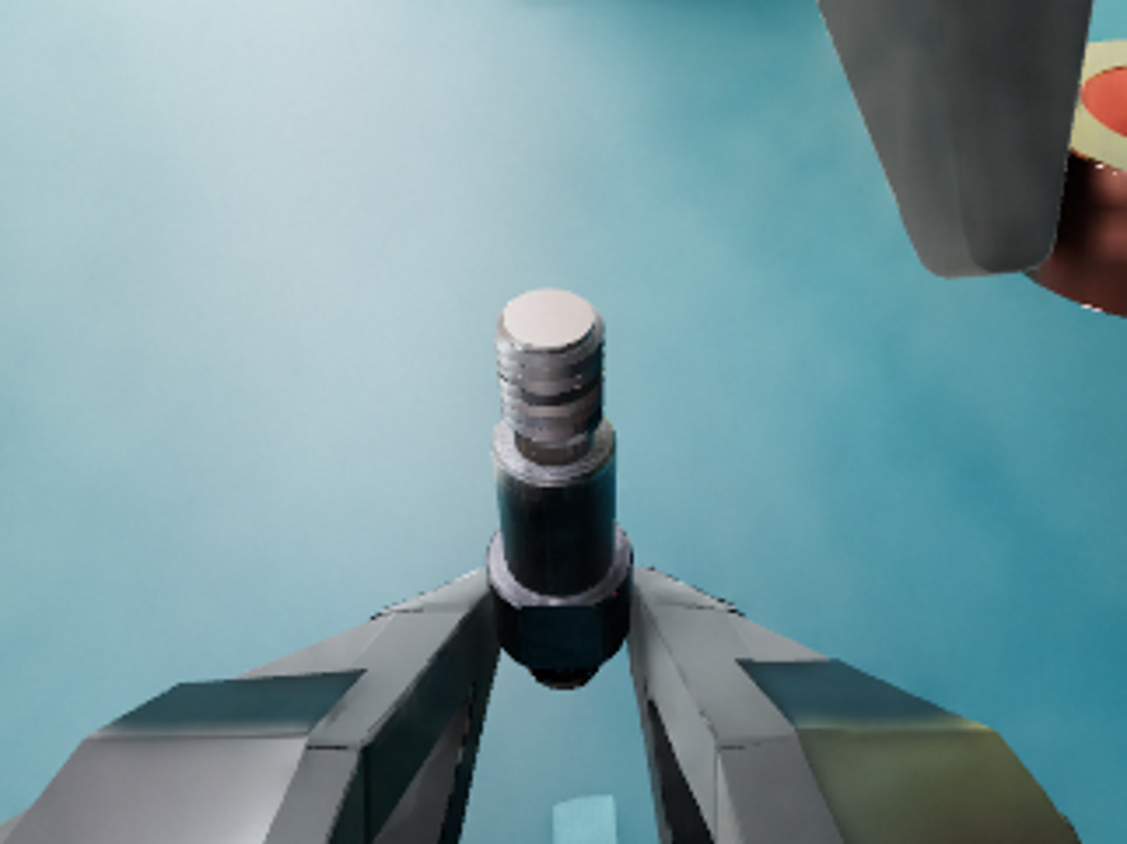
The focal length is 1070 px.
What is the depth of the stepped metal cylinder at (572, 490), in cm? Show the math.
Real span ≈ 1.4 cm
Endpoints: (497, 490), (616, 490)
Apparent span = 616 - 497 = 119 px
Depth = focal length × real span / apparent span = 1070 × 1.4 / 119 = 12.6 cm
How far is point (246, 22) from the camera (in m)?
0.391
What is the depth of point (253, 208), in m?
0.321
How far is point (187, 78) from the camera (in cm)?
36.6
